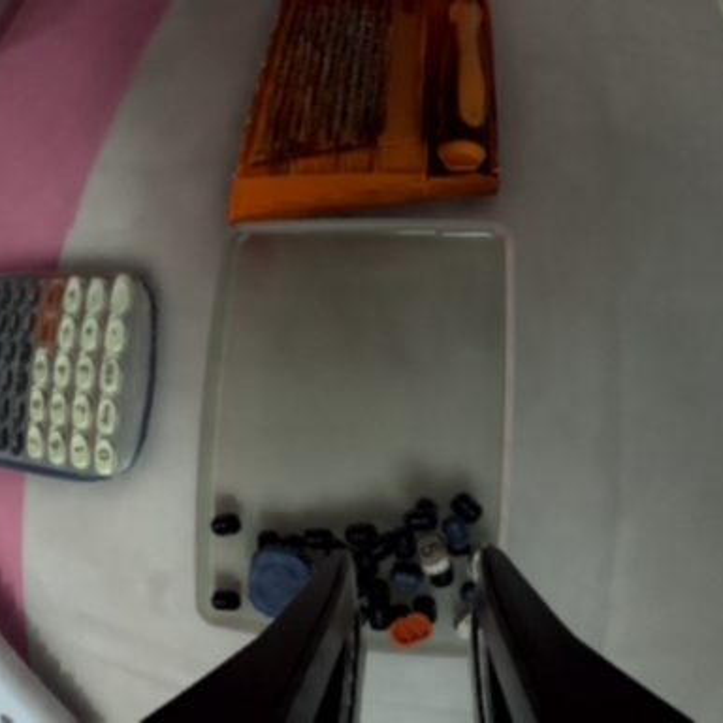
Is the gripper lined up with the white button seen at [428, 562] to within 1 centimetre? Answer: No
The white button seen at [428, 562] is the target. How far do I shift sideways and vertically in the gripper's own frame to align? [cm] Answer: right: 0.4 / down: 2.1
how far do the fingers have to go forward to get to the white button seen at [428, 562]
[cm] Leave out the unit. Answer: 2.4
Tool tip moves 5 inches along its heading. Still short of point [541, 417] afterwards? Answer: No
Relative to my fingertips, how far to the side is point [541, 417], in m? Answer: right: 0.037
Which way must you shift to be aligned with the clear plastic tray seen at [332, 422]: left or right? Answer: left
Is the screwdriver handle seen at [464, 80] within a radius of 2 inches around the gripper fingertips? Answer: No
